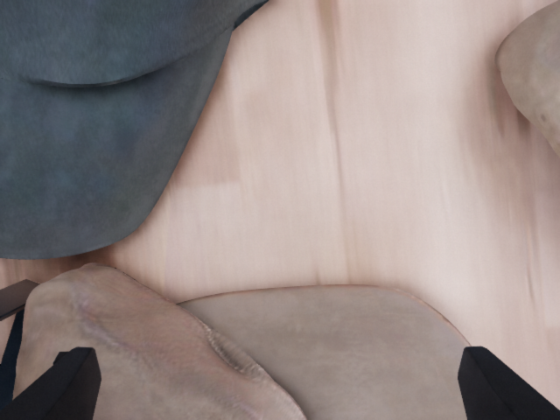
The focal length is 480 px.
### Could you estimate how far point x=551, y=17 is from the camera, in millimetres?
The camera is 180 millimetres from point x=551, y=17.

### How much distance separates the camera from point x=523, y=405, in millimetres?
Estimated at 85 millimetres.

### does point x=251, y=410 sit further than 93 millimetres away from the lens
Yes.

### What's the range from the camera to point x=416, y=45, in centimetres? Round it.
It's roughly 23 centimetres from the lens.

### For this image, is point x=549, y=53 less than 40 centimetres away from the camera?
Yes.

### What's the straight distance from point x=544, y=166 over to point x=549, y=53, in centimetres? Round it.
About 7 centimetres apart.

